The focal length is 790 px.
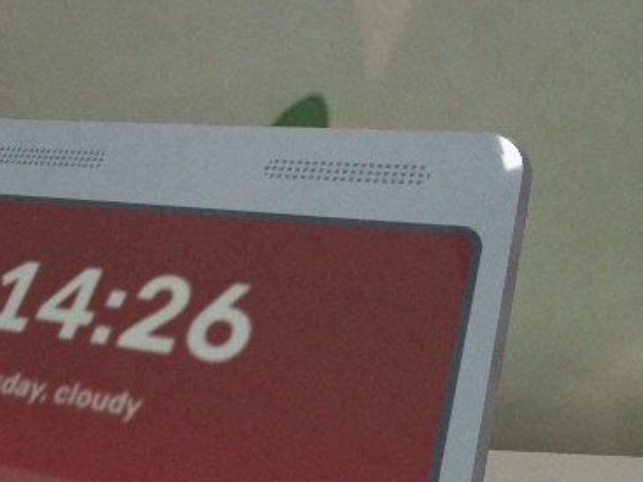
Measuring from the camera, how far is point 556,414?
38.6 cm

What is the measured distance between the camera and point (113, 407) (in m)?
0.13

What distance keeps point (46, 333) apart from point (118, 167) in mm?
36

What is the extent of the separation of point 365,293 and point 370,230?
0.039ft

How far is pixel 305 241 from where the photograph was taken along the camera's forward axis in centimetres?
13.7

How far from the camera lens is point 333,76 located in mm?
365

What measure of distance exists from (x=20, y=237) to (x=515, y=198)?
0.315 ft

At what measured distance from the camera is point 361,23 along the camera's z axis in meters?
0.36

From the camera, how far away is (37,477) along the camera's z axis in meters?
0.13

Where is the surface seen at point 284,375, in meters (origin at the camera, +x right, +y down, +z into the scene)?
(-0.006, 0.021, 0.125)

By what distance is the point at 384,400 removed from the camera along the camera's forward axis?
0.12 metres

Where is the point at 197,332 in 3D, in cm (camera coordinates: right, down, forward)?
(-2.1, 1.5, 13.5)

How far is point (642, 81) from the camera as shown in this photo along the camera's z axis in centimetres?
35.3

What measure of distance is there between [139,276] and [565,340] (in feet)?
0.92

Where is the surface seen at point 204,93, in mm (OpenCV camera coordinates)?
(-54, -68, 367)

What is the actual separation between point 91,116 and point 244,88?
0.237 feet

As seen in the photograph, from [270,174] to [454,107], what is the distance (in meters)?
0.24

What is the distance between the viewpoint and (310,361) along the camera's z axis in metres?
0.12
